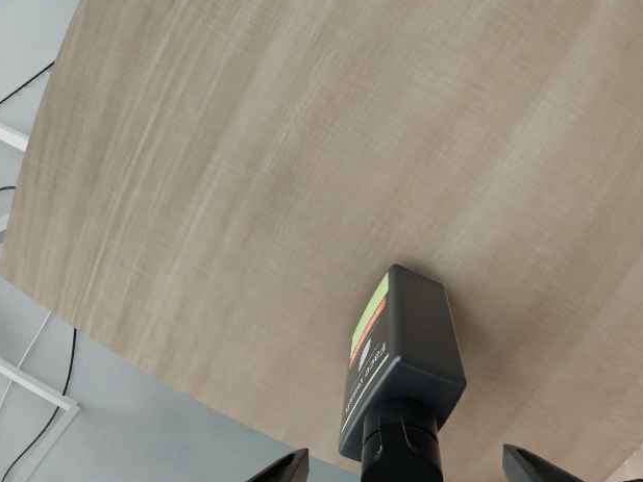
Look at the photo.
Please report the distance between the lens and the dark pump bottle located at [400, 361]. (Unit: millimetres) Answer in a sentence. Measured from the camera, the dark pump bottle located at [400, 361] is 196mm away.
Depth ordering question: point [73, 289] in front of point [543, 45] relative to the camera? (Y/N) N
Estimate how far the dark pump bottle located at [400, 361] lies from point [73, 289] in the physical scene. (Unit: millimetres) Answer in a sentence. Measured point to point, point [73, 289] and the dark pump bottle located at [400, 361] are 240mm apart.
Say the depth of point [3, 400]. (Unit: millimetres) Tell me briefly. The camera's distance to point [3, 400] comes out to 1414mm.
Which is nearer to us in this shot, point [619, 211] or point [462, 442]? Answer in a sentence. Of point [619, 211] and point [462, 442], the one in front from the camera's view is point [619, 211].
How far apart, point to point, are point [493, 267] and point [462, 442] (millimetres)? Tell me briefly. The 3D distance between point [493, 267] and point [462, 442] comes to 136mm.
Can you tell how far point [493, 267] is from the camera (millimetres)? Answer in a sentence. Relative to the camera, point [493, 267] sits at a depth of 284mm.
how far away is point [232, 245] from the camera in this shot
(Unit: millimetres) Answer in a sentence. From where the picture was taken, point [232, 245] is about 299mm away.
